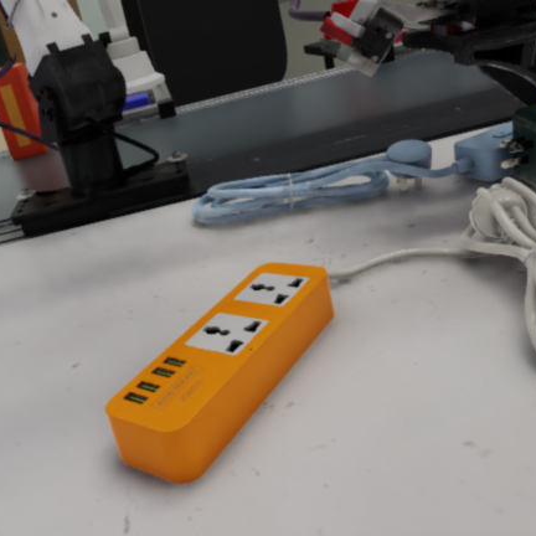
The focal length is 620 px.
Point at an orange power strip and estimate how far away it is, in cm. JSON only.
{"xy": [163, 407], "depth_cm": 29.0}
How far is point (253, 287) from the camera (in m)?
0.383
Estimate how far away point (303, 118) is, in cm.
86.2
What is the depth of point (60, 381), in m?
0.392
